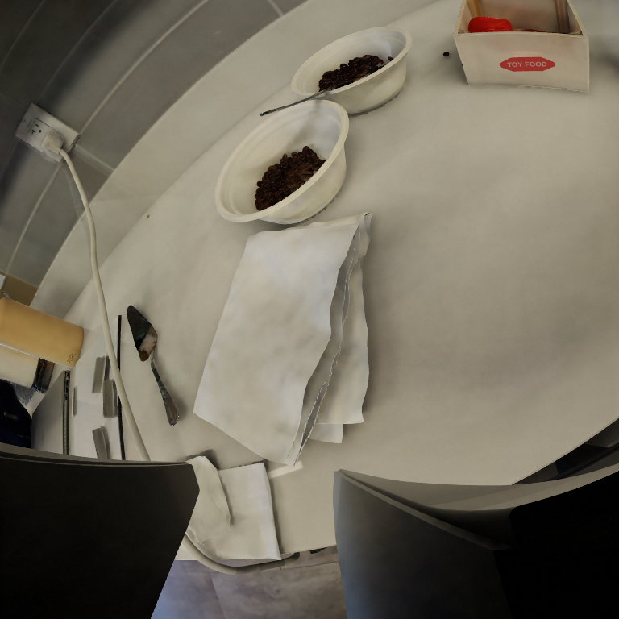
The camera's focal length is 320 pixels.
Operator: how far is it the white power cable seen at (120, 384) to the yellow water bottle seen at (64, 346)
A: 10.3 centimetres B: 35.8 centimetres C: 5.5 centimetres D: 19.2 centimetres
Robot: B
Operator: Which one is closer to the lens, the white paper towel seen at (291, 316) or the white bowl seen at (255, 152), in this image?
A: the white paper towel B: the white bowl
Robot: A
Operator: Please compare the white power cable seen at (120, 384) and point (126, 333) and say which is nearer to the camera.
A: point (126, 333) B: the white power cable seen at (120, 384)
Robot: B
Operator: Please identify which of the yellow water bottle seen at (64, 346) and point (247, 26) is nearest the camera.
A: point (247, 26) B: the yellow water bottle seen at (64, 346)
Robot: A
Operator: Please identify which of point (600, 208) and point (209, 405) is nearest the camera.
A: point (600, 208) B: point (209, 405)
Robot: A
Operator: Find the distance between point (70, 76) and the camera.
A: 143.1 centimetres B: 31.0 centimetres C: 66.6 centimetres D: 14.4 centimetres
Robot: B
